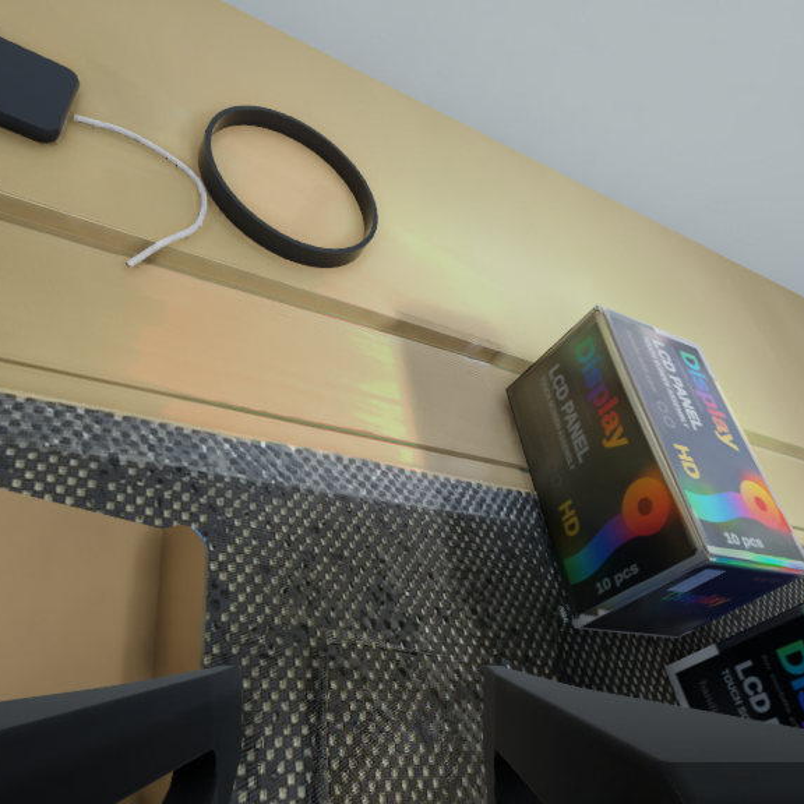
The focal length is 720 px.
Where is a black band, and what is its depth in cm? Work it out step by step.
Position in the image: (233, 116)
Edges: (205, 132), (369, 242)
Span in the image = √((369 − 205)² + (242 − 132)²) = 197 px
True span ≈ 13.4 cm
Distance from the camera = focal length × true span ÷ span in the image = 720 × 13.4 ÷ 197 = 49.0 cm
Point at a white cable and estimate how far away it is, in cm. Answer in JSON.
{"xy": [169, 240], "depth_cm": 43.2}
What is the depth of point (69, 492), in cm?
31.0
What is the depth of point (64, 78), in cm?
45.5
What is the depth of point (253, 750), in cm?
29.0
